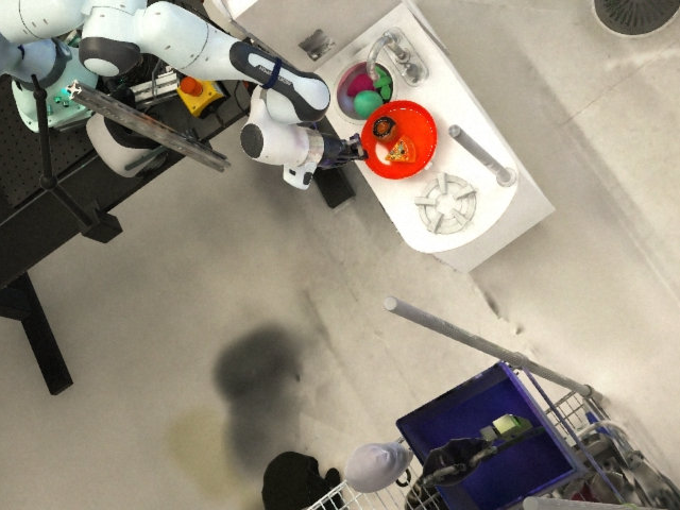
Input: Can you measure the orange pizza slice toy @ (x=407, y=151) to the yellow emergency stop box @ (x=201, y=106)? Use feet. Return JSON.
Output: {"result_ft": 1.5}
Input: Please compute the straight-line distance between pixel (x=364, y=7) and the red plate @ (x=420, y=130). Use feet. Return JSON.
Output: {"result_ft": 1.0}
Input: What's the 3D distance pixel (x=675, y=156) to pixel (x=129, y=444)? Use feet. Return JSON.
Output: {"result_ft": 5.5}
